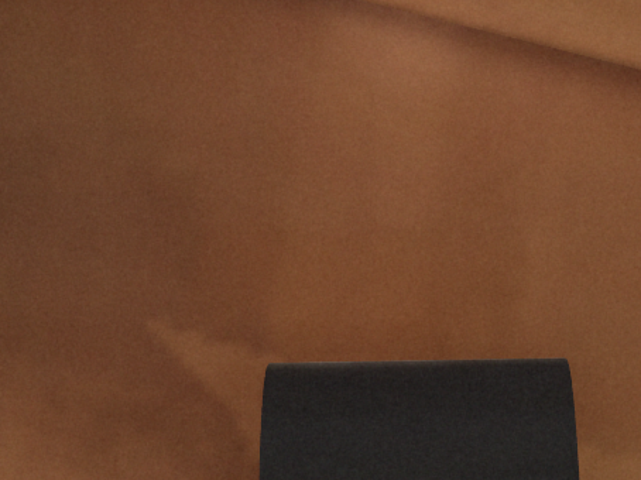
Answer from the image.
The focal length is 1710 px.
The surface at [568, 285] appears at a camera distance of 23.7 cm.
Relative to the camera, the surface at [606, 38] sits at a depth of 21.8 cm.
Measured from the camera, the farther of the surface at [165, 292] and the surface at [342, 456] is the surface at [165, 292].
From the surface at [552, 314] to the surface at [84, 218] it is 6.7 cm.
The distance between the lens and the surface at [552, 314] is 23.7 cm.
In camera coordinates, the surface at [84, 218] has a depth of 24.4 cm.
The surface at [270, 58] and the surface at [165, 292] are 3.6 cm apart.
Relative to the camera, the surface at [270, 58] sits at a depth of 24.3 cm.
